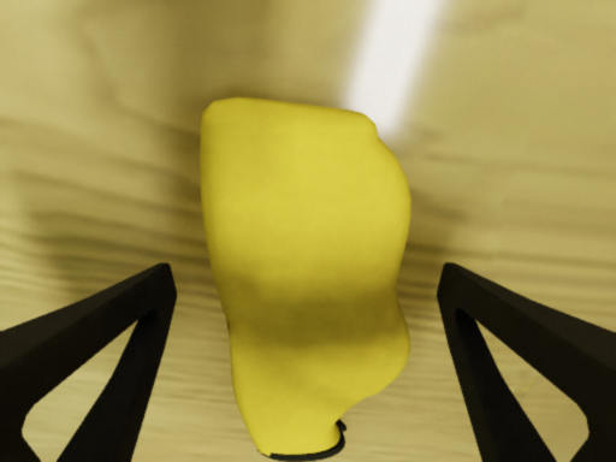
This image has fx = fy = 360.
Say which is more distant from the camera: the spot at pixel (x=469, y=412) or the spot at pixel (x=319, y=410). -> The spot at pixel (x=319, y=410), by depth.
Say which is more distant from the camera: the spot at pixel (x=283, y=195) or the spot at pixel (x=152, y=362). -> The spot at pixel (x=152, y=362), by depth.
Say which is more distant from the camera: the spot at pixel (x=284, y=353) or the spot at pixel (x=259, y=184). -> The spot at pixel (x=284, y=353), by depth.
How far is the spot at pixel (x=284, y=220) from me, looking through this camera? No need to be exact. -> Roughly 8cm from the viewpoint.
